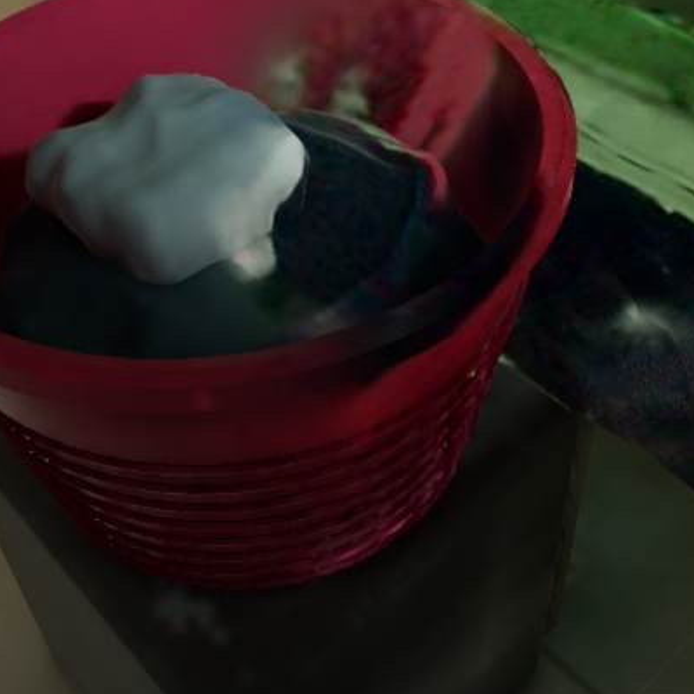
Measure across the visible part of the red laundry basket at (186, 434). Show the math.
Physical size ~ 31.3 cm
Edge pixels: (7, 440), (493, 12)
Apparent size = sqrt((493 - 7)**2 + (440 - 12)**2) = 648 px
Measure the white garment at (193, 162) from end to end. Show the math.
Physical size ~ 11.2 cm
Edge pixels: (76, 234), (273, 114)
Apparent size = sqrt((273 - 76)**2 + (234 - 114)**2) = 231 px
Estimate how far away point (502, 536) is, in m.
0.610
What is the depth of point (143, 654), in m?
0.519
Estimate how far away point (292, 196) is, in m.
0.493
